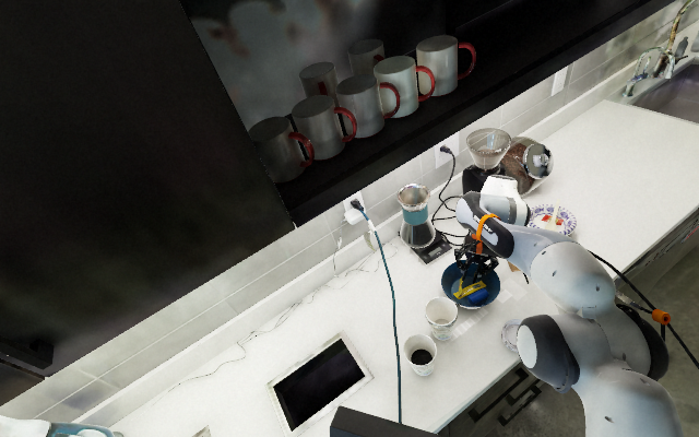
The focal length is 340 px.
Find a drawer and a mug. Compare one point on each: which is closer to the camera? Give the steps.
Drawer: pixel (516, 369), depth ≈ 100.7 cm
Mug: pixel (447, 75), depth ≈ 69.1 cm
Comparison: 69.1 < 100.7
Closer to the camera: mug
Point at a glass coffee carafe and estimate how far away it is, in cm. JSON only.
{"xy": [416, 235], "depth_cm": 120.4}
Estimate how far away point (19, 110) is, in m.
0.33
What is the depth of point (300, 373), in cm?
108.5
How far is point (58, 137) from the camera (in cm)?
35.9
